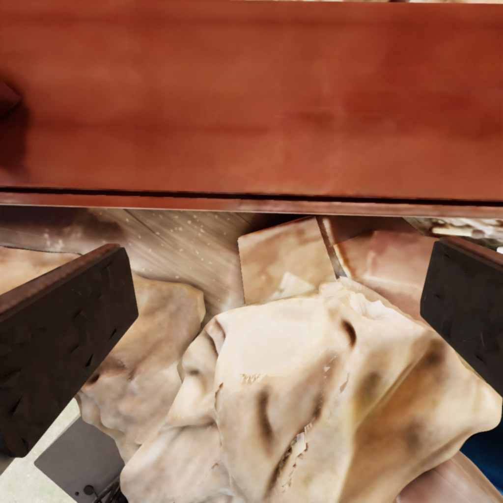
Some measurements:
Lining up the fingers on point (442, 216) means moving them 4.1 inches to the right and 0.1 inches up.
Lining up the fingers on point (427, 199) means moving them 3.8 inches to the right and 0.4 inches up.
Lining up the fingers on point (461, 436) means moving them 4.2 inches to the right and 4.3 inches down.
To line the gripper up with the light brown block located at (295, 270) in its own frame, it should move 0.8 inches to the right and 1.6 inches down.
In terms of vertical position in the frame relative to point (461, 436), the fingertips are further up.
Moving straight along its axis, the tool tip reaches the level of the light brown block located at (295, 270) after 3.9 inches.
